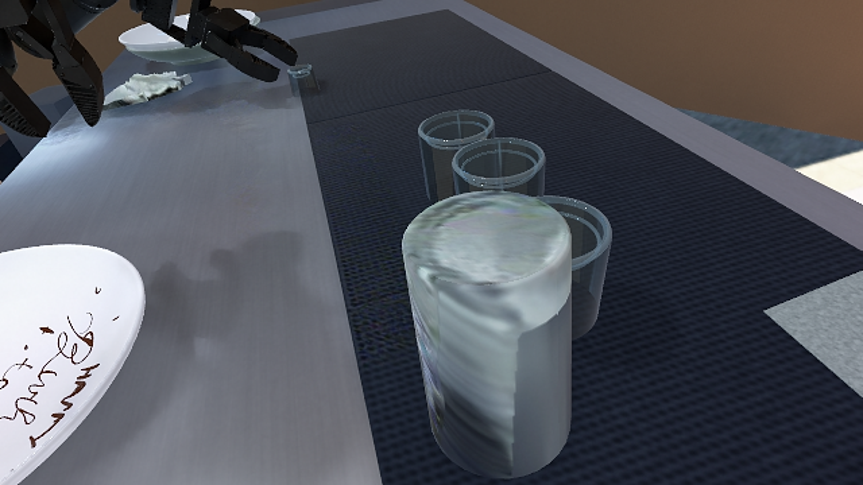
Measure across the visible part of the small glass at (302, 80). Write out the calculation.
Physical span ≈ 6.0 cm
Edges: (297, 64), (307, 95)
Apparent span = √((307 - 297)² + (95 - 64)²) = 33 px
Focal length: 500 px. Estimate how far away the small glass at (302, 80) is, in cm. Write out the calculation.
Depth = focal length × physical span / apparent span = 500 × 6.0 / 33 = 90.9 cm
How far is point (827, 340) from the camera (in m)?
0.346
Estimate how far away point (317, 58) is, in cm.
108.4
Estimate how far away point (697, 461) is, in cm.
29.1
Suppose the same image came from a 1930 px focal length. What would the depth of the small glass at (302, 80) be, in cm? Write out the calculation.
Depth = focal length × physical span / apparent span = 1930 × 6.0 / 33 = 350.9 cm
